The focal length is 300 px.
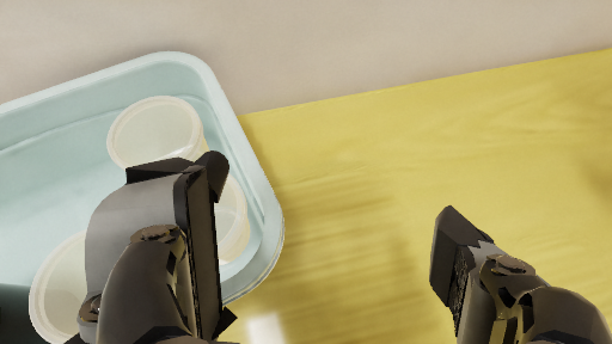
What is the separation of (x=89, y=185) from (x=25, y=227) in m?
0.050

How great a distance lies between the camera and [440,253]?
0.094 metres

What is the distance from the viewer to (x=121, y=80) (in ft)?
0.611

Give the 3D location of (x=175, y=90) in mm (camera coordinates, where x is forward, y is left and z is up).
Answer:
(209, 91, 57)

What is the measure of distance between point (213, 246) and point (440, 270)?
7.2 cm

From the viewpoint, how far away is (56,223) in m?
0.220

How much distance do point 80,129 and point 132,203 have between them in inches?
6.87

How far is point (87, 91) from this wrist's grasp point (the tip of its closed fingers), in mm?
169

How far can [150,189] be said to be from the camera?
70mm

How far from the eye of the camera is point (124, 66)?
184mm

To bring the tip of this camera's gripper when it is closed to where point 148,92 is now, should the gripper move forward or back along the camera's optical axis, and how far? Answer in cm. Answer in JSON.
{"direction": "forward", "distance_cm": 8.3}

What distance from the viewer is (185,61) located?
7.30 inches

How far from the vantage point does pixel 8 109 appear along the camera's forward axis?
0.170 meters

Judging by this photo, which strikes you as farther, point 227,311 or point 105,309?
point 227,311

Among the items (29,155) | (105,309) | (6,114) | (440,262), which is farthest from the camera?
(29,155)

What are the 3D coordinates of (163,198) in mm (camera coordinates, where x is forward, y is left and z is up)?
(69, 33, -6)

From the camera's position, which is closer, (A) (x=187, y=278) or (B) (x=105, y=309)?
(B) (x=105, y=309)

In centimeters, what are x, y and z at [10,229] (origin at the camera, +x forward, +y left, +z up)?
(21.9, 21.6, -4.2)

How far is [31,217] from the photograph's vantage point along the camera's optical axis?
8.77 inches

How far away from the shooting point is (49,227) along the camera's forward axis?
21.9 centimetres

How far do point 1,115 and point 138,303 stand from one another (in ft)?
0.677

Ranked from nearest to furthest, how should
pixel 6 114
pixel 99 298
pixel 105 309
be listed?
pixel 105 309 < pixel 99 298 < pixel 6 114

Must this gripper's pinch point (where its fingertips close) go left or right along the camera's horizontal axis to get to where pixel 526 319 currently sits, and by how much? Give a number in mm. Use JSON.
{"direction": "right", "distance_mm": 23}

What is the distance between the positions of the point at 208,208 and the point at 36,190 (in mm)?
214

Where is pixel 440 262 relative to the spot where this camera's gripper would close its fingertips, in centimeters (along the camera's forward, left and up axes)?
(-2.5, -3.4, -0.8)

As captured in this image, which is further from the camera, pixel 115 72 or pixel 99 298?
pixel 115 72

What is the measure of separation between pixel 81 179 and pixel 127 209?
211 mm
